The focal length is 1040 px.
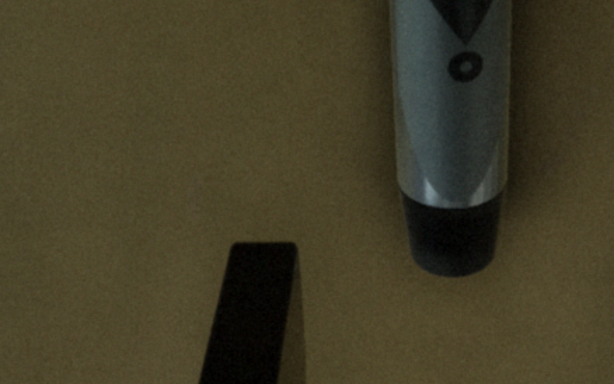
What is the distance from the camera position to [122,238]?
0.533 feet

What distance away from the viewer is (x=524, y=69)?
14.1 cm

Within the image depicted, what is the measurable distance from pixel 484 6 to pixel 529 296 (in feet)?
0.194

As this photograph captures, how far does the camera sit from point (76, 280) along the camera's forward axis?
168 millimetres

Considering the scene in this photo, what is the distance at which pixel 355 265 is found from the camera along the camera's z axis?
0.162 metres

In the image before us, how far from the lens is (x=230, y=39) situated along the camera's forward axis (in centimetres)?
14.2

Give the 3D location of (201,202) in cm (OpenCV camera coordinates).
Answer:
(-1.6, 0.2, 15.8)

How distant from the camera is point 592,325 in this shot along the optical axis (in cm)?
16.6

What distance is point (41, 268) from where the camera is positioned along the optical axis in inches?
6.57

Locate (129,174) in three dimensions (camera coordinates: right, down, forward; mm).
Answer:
(-26, -3, 156)

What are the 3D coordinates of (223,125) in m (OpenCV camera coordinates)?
(-0.012, -0.010, 0.150)

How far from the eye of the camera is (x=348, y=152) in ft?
0.495

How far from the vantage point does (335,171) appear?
0.153 metres
